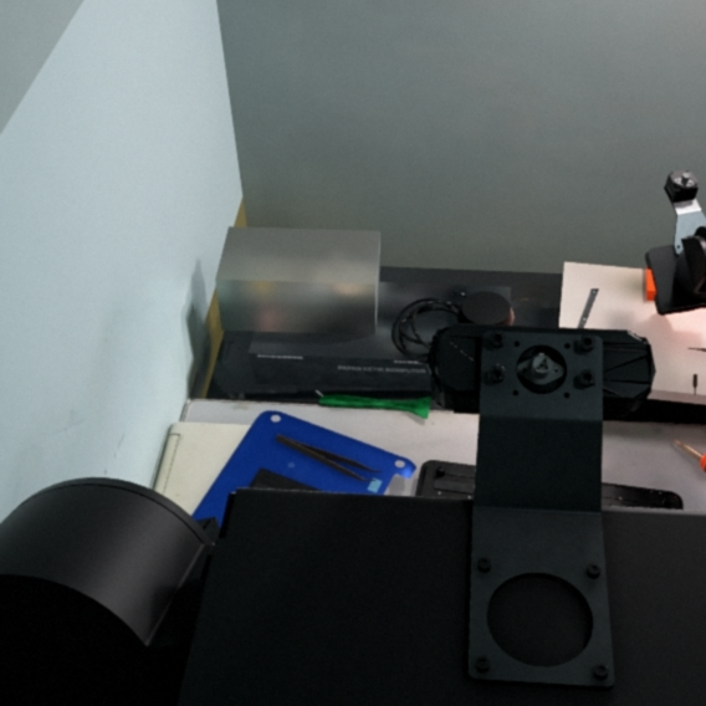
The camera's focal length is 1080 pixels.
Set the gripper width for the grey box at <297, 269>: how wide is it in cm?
12 cm
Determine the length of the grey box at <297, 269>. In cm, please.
18 cm
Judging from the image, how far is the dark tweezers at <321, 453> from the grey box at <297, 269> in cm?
20 cm
